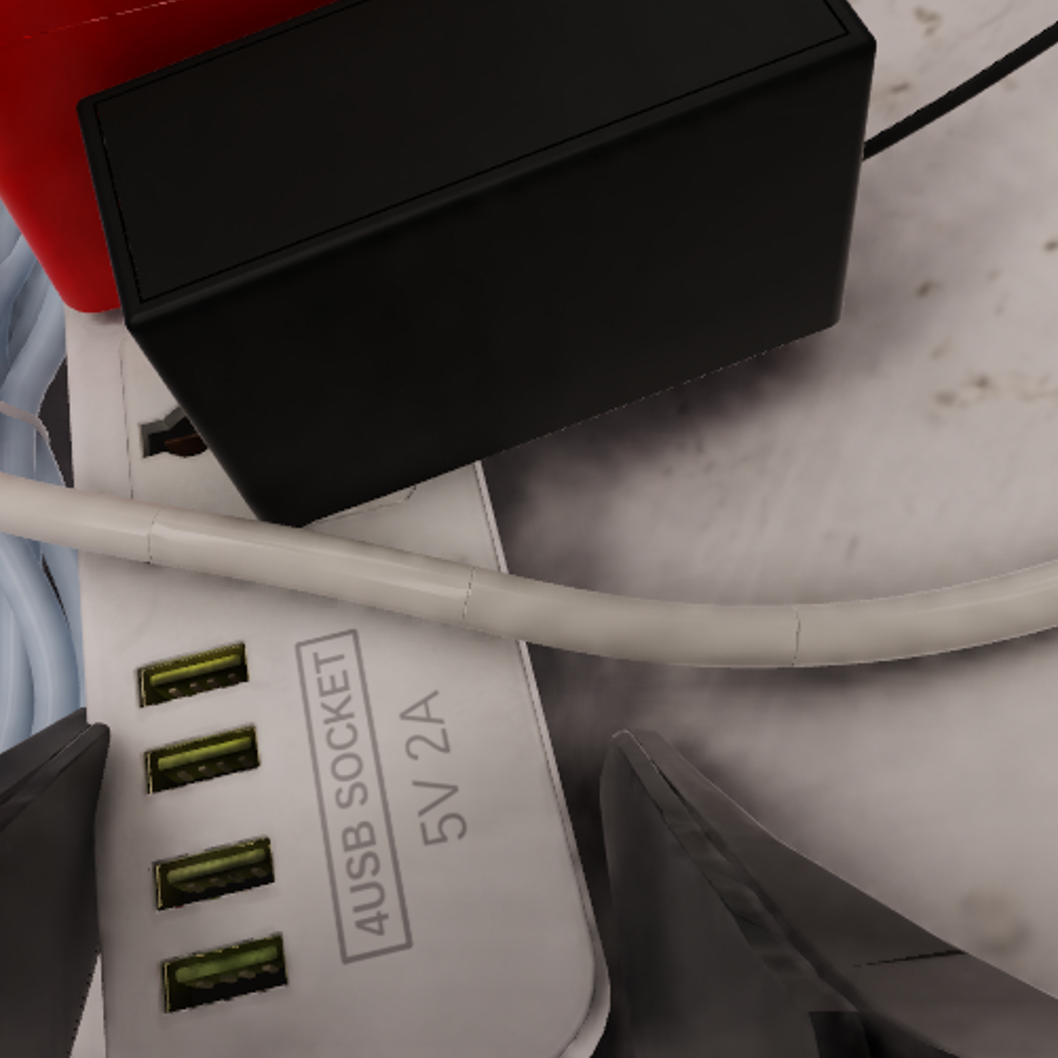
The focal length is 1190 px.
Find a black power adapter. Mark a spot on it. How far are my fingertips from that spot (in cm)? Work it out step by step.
Where the fingertips would meet: pixel (360, 706), depth ≈ 13.9 cm
Black power adapter: pixel (326, 347), depth ≈ 11.4 cm
Forward = object depth - fingertip depth = 11.4 - 13.9 = -2.5 cm
Right of the fingertips ≈ -0.1 cm
Down from the fingertips ≈ -4.0 cm
Distance = sqrt(forward^2 + right^2 + down^2) = sqrt((-2.5)^2 + (-0.1)^2 + (-4.0)^2) = 4.7 cm
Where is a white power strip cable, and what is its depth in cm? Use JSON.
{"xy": [953, 617], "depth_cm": 12.8}
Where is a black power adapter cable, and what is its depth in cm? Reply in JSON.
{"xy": [902, 127], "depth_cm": 13.8}
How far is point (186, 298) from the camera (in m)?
0.104
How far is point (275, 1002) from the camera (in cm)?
11.6
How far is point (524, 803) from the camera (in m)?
0.122
